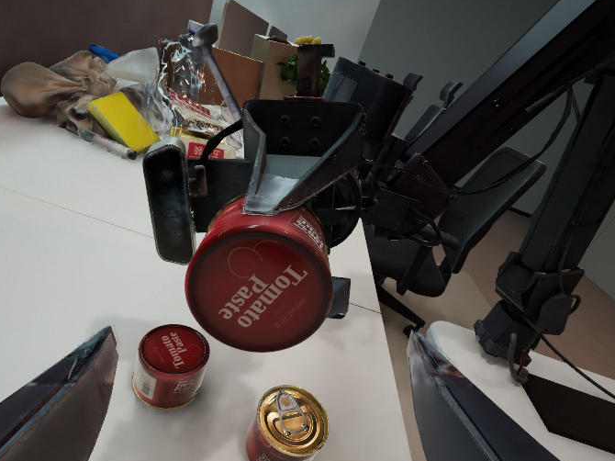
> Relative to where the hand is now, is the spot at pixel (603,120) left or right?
Right
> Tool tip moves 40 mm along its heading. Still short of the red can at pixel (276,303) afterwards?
No
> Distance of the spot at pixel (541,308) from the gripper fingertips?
429 mm
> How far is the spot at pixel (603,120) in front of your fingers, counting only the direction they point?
252 mm
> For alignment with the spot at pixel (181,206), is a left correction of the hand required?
Yes
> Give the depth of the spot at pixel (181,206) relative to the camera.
213 mm
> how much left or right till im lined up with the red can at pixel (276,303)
Right: 3 mm
